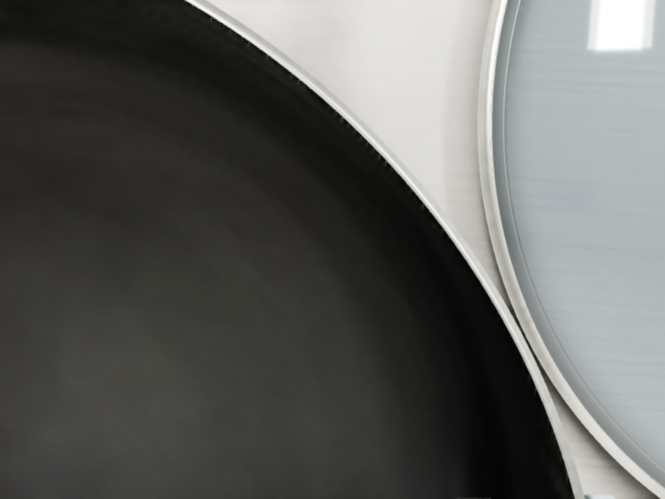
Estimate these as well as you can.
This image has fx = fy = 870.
Checking the surface at <238, 487> against the surface at <278, 80>, the farther from the camera turns out to be the surface at <238, 487>.
The surface at <19, 471> sits 23.7 centimetres from the camera.
The estimated distance from the surface at <123, 399> to the surface at <278, 80> is 10.2 centimetres.
Between the surface at <389, 61> and the surface at <238, 487>, the distance is 12.1 centimetres.
The surface at <389, 61> has a depth from the camera of 22.5 centimetres.
